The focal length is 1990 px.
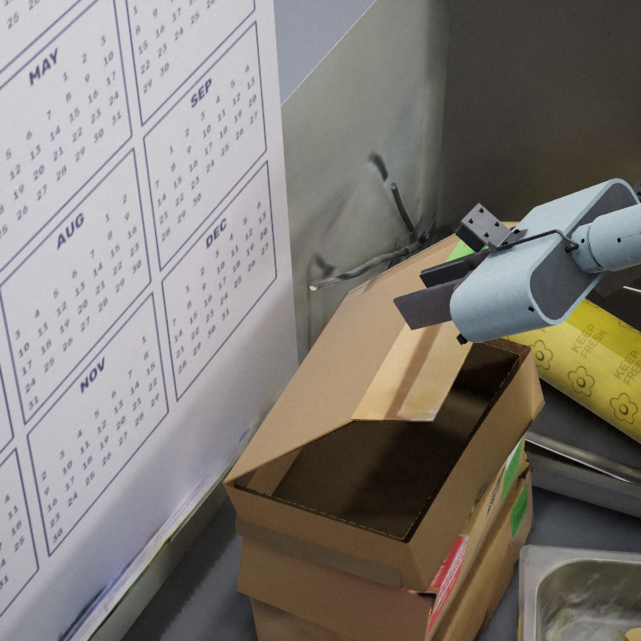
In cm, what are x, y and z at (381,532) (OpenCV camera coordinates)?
(5.5, 19.4, 181.7)

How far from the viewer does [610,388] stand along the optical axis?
2101 millimetres

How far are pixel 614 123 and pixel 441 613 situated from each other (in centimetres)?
60.6

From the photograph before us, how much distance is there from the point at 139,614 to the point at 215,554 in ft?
0.351

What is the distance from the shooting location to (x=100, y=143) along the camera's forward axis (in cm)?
151.6

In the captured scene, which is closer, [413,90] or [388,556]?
[388,556]

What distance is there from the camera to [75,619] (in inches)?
66.39

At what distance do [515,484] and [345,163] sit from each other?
0.386 metres

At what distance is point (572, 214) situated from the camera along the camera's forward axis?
4.876ft

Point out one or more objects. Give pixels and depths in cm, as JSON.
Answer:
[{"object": "grey cable", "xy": [349, 274], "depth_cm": 215.5}]

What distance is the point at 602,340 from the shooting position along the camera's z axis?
2121 mm

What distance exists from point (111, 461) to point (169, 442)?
99 mm

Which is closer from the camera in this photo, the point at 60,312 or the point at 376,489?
the point at 60,312

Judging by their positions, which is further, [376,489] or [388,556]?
[376,489]

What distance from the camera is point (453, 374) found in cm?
164.5

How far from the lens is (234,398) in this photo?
1864mm

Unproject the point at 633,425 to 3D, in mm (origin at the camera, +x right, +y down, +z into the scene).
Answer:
(330, 110, 2093)

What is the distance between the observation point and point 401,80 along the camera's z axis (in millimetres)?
2174
